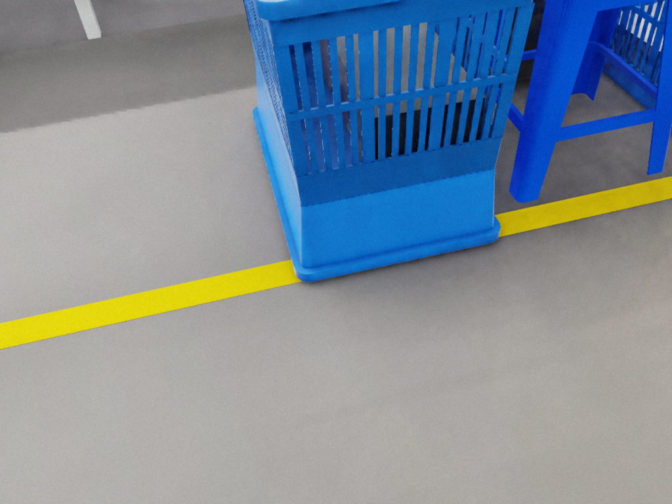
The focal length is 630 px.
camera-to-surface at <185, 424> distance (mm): 1009
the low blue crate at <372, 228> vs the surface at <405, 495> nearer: surface at <405, 495>
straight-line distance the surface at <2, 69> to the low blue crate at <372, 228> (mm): 1355
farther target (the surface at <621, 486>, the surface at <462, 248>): surface at <462, 248>
